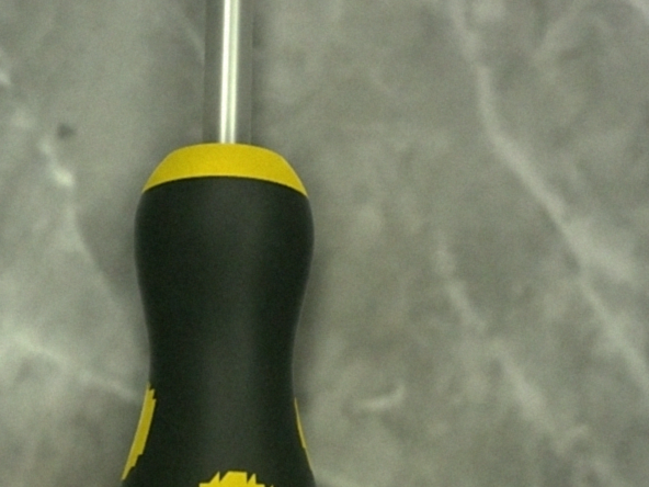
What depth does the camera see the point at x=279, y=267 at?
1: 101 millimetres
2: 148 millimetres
2
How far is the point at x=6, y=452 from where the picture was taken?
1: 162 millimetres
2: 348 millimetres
1
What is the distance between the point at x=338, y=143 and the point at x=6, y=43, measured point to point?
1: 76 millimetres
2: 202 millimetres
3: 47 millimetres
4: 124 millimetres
3
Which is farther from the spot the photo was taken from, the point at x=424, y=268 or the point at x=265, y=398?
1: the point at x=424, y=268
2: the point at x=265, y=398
1
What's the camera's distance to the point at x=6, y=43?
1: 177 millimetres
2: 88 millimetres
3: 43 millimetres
1
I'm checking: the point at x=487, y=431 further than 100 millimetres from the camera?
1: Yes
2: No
1
